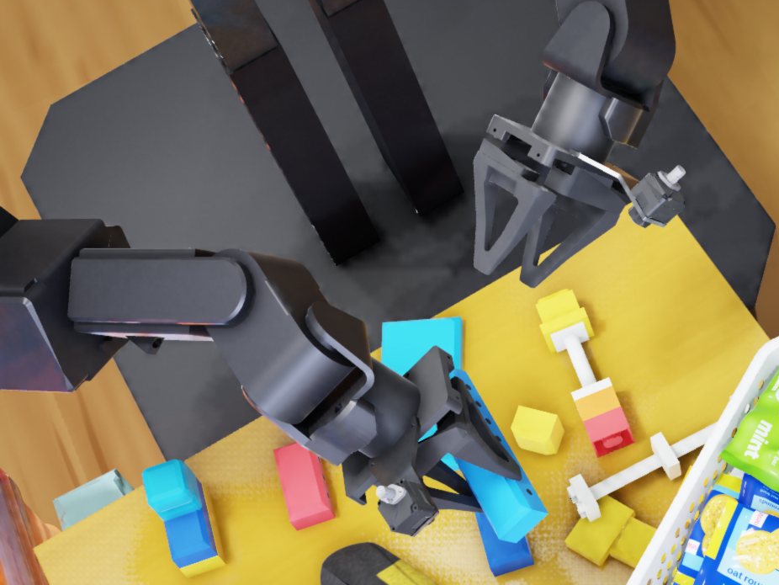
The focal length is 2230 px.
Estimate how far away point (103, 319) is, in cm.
148.1
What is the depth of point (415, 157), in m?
2.086
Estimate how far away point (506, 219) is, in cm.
215.2
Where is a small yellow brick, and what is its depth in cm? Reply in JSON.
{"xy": [548, 433], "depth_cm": 173.1}
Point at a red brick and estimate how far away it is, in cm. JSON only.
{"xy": [292, 470], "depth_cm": 176.5}
